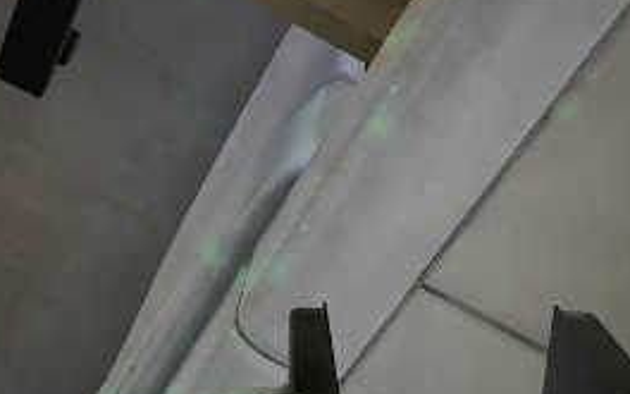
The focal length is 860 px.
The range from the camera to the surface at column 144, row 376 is 39.6 centimetres.
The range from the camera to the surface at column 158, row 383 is 39.0 centimetres.
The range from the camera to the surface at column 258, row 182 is 37.2 centimetres.
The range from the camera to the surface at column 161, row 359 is 38.8 centimetres.
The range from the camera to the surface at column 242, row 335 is 29.8 centimetres.
